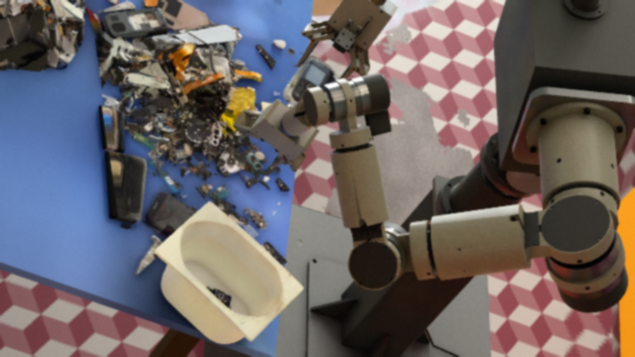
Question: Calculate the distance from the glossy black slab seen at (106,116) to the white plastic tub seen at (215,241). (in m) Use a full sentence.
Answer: The Euclidean distance from the glossy black slab seen at (106,116) to the white plastic tub seen at (215,241) measures 0.29 m.

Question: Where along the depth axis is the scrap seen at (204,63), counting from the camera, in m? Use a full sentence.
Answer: The distance between the camera and the scrap seen at (204,63) comes out to 3.83 m.

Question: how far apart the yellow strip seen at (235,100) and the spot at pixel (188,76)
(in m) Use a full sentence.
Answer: The 3D distance between the yellow strip seen at (235,100) and the spot at pixel (188,76) comes to 0.09 m.

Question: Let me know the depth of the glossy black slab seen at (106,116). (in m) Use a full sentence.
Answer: Seen from the camera, the glossy black slab seen at (106,116) lies at a depth of 3.73 m.

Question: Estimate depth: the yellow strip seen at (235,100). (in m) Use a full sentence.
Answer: Looking through the camera, the yellow strip seen at (235,100) is about 3.84 m away.

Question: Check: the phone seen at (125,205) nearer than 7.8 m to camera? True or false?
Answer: true

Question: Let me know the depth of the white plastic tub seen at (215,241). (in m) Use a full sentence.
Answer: Seen from the camera, the white plastic tub seen at (215,241) lies at a depth of 3.62 m.

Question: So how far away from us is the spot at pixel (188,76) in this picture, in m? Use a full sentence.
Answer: From the lens, the spot at pixel (188,76) is about 3.81 m away.

